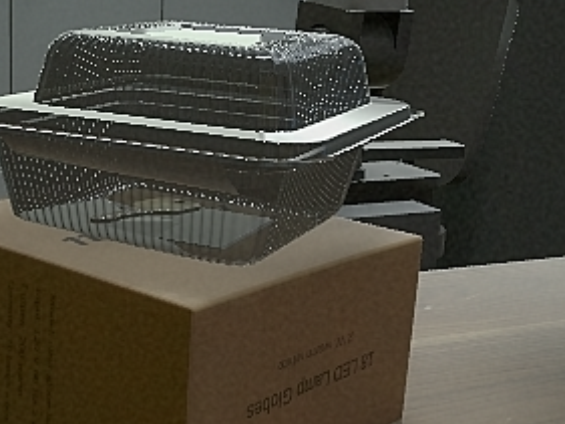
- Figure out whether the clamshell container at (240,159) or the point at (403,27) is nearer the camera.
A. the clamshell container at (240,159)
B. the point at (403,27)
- A. the clamshell container at (240,159)
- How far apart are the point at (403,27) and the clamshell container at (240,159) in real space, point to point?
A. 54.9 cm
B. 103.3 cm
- A. 54.9 cm
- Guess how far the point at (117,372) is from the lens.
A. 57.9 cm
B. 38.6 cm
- B. 38.6 cm
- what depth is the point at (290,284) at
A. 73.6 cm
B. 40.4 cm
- B. 40.4 cm
